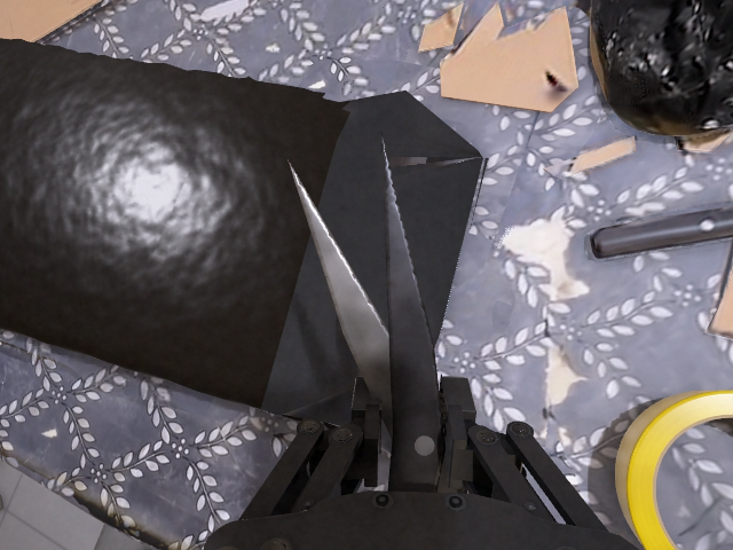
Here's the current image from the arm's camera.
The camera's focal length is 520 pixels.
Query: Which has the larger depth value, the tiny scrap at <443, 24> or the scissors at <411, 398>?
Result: The tiny scrap.
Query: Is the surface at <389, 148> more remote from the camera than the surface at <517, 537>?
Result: Yes.
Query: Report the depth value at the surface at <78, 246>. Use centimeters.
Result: 30.9 centimeters.
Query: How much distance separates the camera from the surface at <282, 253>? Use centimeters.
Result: 27.5 centimeters.
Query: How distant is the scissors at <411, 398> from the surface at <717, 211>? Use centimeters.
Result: 26.5 centimeters.
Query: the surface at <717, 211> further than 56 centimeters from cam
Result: No.
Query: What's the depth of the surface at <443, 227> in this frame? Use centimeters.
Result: 35.1 centimeters.
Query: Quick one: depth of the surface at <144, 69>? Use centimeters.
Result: 32.5 centimeters.
